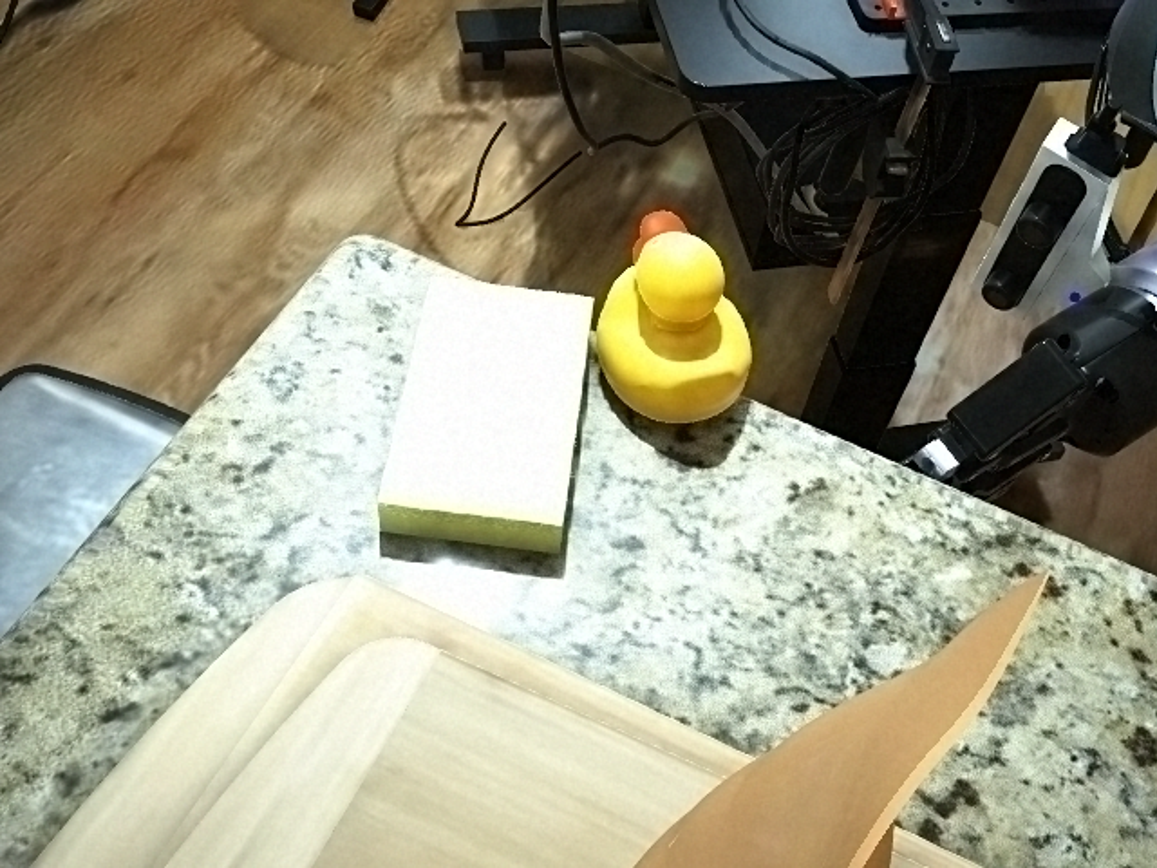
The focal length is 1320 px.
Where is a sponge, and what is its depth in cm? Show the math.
Position in the image: (525, 386)
Edge pixels: (399, 402), (578, 425)
Apparent size = sqrt((578 - 399)^2 + (425 - 402)^2) = 180 px
True size: about 7.0 cm
Depth = focal length * true size / apparent size = 1320 * 7.0 / 180 = 51.3 cm
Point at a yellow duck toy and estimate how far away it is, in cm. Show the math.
Position in the image: (675, 275)
Edge pixels: (634, 246), (701, 419)
Apparent size = sqrt((701 - 634)^2 + (419 - 246)^2) = 186 px
True size: about 7.6 cm
Depth = focal length * true size / apparent size = 1320 * 7.6 / 186 = 53.9 cm
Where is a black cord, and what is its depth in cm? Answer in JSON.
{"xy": [742, 4], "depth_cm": 86.6}
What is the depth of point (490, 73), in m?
1.914
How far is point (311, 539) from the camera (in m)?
0.499
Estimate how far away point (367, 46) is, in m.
1.911
